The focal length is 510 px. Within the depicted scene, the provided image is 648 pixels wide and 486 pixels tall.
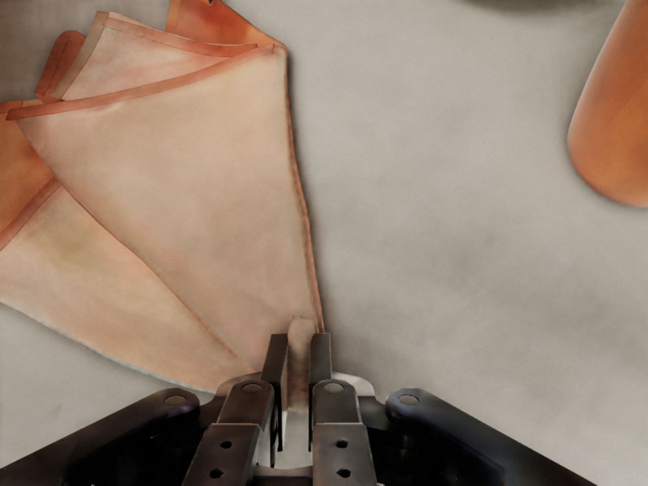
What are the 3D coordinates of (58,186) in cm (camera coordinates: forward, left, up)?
(20.4, 10.6, 2.3)

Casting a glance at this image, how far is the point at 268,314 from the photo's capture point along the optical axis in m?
0.185

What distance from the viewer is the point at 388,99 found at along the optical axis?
0.718 feet

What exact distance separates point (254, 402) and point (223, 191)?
0.096 metres

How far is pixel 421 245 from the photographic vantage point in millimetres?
200

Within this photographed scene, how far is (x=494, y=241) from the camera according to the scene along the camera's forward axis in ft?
0.657

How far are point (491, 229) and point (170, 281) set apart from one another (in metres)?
0.125

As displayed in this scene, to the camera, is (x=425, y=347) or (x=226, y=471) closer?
(x=226, y=471)

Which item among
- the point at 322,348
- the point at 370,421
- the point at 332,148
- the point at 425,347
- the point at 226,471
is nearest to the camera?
the point at 226,471

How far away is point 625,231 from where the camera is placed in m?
0.200

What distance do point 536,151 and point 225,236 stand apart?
0.431ft

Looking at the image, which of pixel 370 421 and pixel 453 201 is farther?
pixel 453 201

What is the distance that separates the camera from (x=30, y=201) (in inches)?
7.93

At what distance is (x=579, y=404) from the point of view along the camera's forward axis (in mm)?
183

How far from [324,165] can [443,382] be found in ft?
0.317

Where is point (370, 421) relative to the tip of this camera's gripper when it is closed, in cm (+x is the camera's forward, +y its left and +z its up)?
(-5.1, -2.0, -0.4)

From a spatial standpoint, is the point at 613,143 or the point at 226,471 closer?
the point at 226,471

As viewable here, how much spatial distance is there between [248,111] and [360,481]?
6.12 inches

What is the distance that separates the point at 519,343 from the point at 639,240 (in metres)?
0.064

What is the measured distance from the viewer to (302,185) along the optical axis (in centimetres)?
20.8

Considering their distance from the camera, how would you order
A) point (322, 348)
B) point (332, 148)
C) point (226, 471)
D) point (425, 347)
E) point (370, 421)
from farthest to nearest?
point (332, 148) > point (425, 347) > point (322, 348) > point (370, 421) > point (226, 471)

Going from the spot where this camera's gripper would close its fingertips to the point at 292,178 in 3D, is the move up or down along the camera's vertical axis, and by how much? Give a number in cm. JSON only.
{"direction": "up", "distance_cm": 6.7}

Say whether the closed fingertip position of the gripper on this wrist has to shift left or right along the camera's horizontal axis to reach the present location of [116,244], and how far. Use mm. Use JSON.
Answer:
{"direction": "left", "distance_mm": 72}

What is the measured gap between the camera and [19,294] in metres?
0.193

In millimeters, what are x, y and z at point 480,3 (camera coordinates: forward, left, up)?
(232, -71, 109)

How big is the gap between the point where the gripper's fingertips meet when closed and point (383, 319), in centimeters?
3.5

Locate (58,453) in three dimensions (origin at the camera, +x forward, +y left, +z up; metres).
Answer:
(0.107, 0.056, -0.044)
